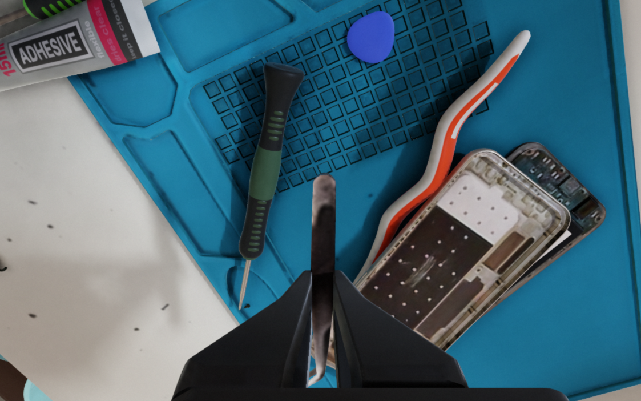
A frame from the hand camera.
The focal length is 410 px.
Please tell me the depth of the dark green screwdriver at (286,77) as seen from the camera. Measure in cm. Looks like 17.2 cm.
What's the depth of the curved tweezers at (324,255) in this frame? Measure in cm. Close to 14.3 cm.
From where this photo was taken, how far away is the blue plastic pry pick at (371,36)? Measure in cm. It's about 18.0 cm away.
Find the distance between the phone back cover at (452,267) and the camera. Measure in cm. Looks like 22.0 cm.
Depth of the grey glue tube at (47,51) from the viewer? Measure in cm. 17.0 cm or so.
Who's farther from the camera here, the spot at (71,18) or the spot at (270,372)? The spot at (71,18) is more distant.
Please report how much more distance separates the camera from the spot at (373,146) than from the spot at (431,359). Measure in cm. About 12.6 cm.
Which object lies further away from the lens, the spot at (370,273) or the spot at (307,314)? Farther: the spot at (370,273)
